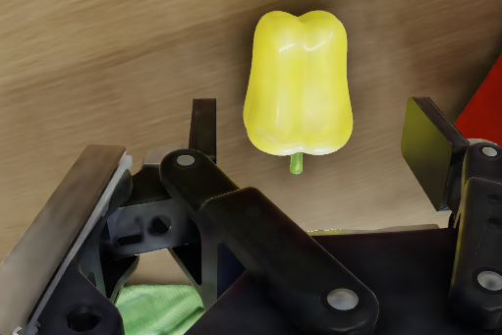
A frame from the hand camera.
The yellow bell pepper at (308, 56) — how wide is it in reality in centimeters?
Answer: 4.3 cm
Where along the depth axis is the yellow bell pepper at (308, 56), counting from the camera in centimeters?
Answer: 19.2 cm
